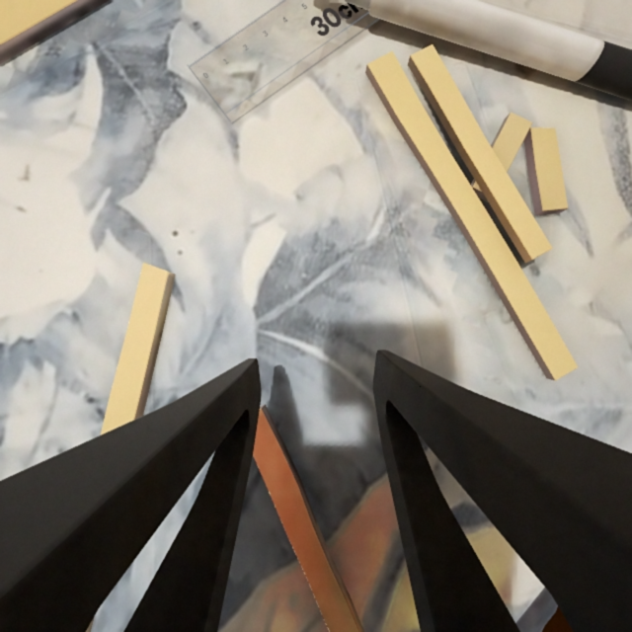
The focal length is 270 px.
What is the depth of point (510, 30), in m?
0.10
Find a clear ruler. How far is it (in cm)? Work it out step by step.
Pixel: (241, 58)
Edge pixels: (263, 13), (305, 73)
Size in the image = sqrt((305 - 263)**2 + (73 - 13)**2) = 73 px
True size ~ 3.0 cm
Depth = focal length * true size / size in the image = 270 * 3.0 / 73 = 11.1 cm
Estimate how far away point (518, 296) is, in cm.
10.3
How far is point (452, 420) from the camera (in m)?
0.04
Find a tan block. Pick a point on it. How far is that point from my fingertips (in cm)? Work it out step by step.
Where the fingertips would meet: pixel (316, 373), depth ~ 8.1 cm
Tan block: pixel (540, 168), depth ~ 10.5 cm
Forward = object depth - fingertip depth = 10.5 - 8.1 = 2.4 cm
Right of the fingertips ~ 8.8 cm
Down from the fingertips ~ -7.5 cm
Distance = sqrt(forward**2 + right**2 + down**2) = sqrt(2.4**2 + 8.8**2 + (-7.5)**2) = 11.8 cm
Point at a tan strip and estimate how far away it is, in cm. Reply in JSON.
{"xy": [150, 285], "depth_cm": 10.2}
